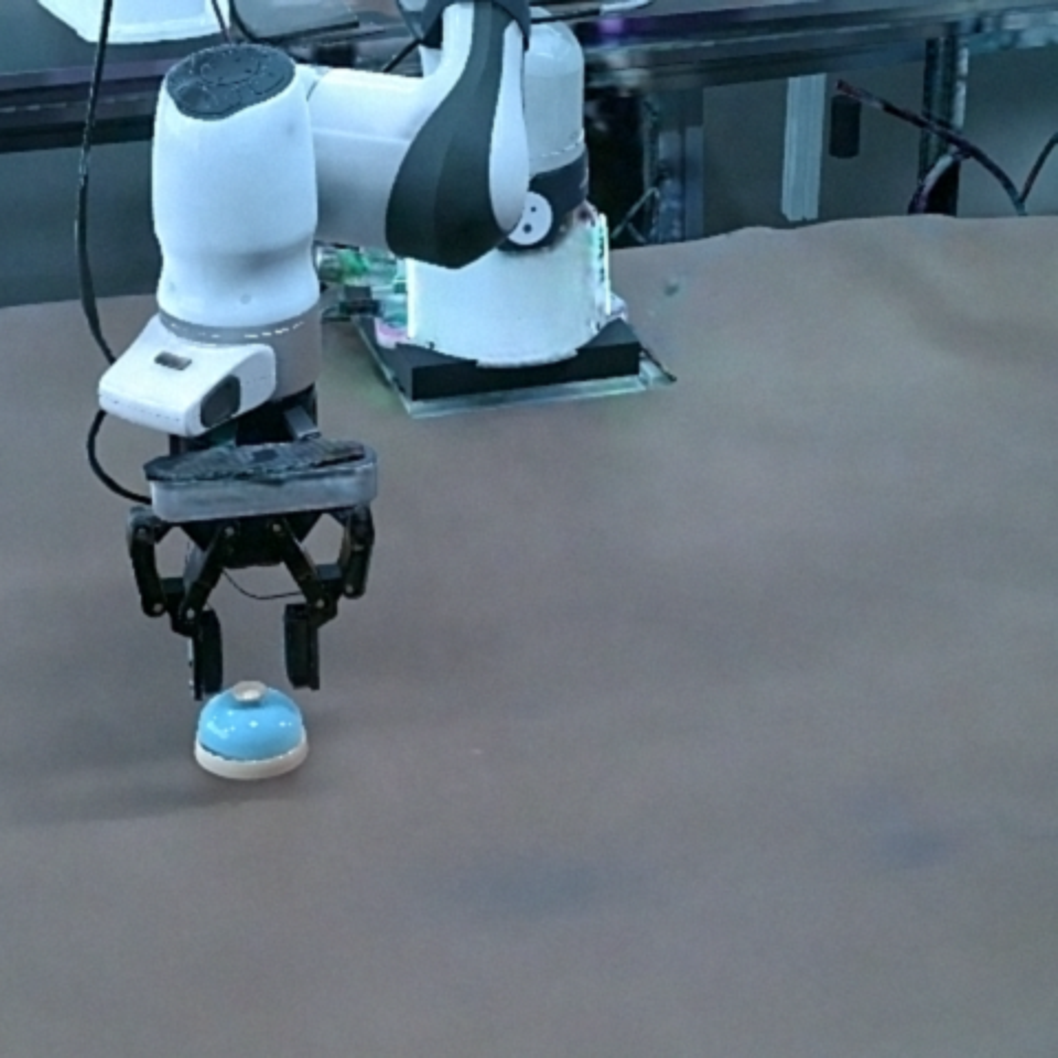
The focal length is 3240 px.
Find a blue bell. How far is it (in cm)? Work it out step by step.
Position in the image: (258, 724)
Edge pixels: (198, 730), (303, 730)
Size in the image = 303 − 198 = 105 px
Actual size ≈ 6.1 cm
Distance from the camera = focal length × actual size ÷ size in the image = 3240 × 6.1 ÷ 105 = 188.2 cm
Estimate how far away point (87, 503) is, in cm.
218.2
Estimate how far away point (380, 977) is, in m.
1.69
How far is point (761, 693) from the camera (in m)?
1.95
